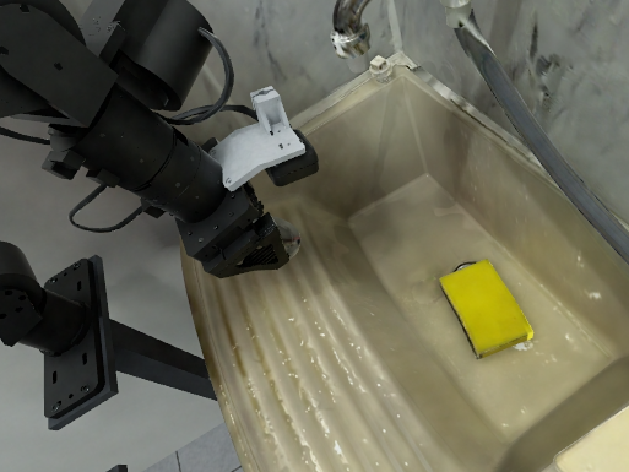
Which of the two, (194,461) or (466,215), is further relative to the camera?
(194,461)

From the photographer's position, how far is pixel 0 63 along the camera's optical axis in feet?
0.604

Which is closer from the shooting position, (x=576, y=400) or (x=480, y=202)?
(x=576, y=400)

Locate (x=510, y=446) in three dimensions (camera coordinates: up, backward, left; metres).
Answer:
(-0.235, -0.427, -0.219)

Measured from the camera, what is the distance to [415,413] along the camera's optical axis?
15.84 inches

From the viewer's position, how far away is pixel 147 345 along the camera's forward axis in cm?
59.3

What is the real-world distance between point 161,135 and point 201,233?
81 millimetres

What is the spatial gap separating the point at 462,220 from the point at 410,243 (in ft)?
0.298

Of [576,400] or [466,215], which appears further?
[466,215]

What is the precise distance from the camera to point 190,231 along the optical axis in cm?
32.6

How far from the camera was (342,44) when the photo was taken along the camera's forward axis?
0.245m

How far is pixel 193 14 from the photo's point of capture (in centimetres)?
27.5

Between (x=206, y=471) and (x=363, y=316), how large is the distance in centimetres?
104.7

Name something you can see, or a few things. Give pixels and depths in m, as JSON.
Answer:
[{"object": "yellow sponge", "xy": [487, 329], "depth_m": 0.498}, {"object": "small white plug", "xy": [377, 65], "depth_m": 0.531}, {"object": "grey hose", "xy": [579, 196], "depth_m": 0.301}]

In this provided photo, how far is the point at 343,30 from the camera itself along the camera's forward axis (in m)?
0.241

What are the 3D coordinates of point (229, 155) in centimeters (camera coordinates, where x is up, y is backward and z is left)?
(6.5, -32.5, 6.8)

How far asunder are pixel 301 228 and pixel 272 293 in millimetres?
114

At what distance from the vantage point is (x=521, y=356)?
49.1cm
